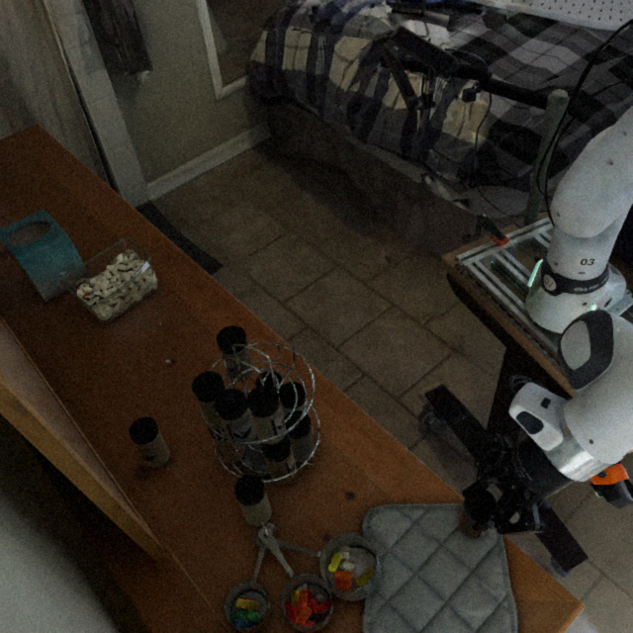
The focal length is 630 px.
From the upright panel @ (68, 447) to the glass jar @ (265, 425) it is 26.0 centimeters.
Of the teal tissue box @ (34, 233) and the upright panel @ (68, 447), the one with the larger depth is the teal tissue box.
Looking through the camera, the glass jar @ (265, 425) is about 87.7 centimeters away.
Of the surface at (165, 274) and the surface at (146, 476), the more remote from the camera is the surface at (165, 274).
